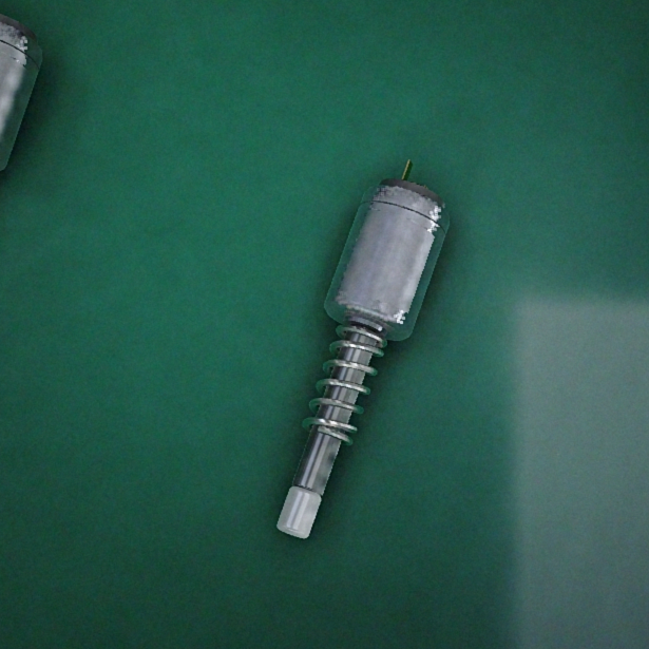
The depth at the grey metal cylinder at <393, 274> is 332 mm.
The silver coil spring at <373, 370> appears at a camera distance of 334 mm.
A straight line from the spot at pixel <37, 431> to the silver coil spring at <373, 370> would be 79 mm long.
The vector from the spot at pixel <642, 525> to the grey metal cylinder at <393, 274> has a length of 80 mm.
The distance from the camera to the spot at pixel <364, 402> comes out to 346 mm.
